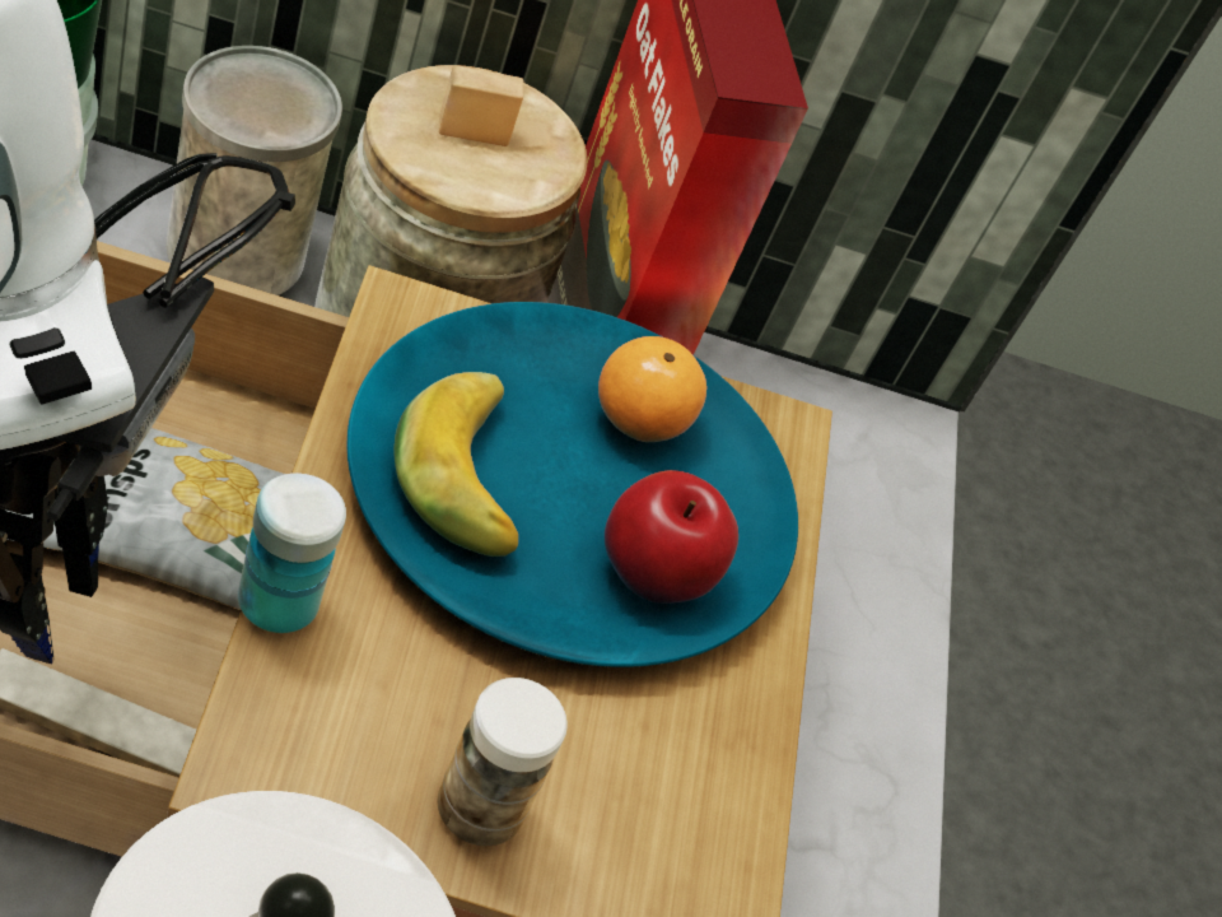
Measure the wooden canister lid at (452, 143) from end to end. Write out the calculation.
True size ≈ 14.3 cm
Endpoints: (365, 121), (584, 176)
Size in the image = √((584 - 365)² + (176 - 121)²) = 226 px
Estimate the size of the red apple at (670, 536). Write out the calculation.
True size ≈ 6.9 cm
Endpoints: (635, 483), (707, 592)
Size in the image = √((707 - 635)² + (592 - 483)²) = 131 px
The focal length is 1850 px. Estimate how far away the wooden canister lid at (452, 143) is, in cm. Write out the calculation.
Depth = focal length × true size / size in the image = 1850 × 14.3 / 226 = 117.1 cm
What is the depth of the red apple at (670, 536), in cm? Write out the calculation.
Depth = focal length × true size / size in the image = 1850 × 6.9 / 131 = 97.4 cm
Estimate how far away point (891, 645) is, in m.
1.22
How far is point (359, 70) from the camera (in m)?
1.28
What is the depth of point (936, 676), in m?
1.21
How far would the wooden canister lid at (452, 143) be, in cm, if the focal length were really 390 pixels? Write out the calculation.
Depth = focal length × true size / size in the image = 390 × 14.3 / 226 = 24.7 cm
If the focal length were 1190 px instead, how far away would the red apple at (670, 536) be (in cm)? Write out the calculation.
Depth = focal length × true size / size in the image = 1190 × 6.9 / 131 = 62.7 cm
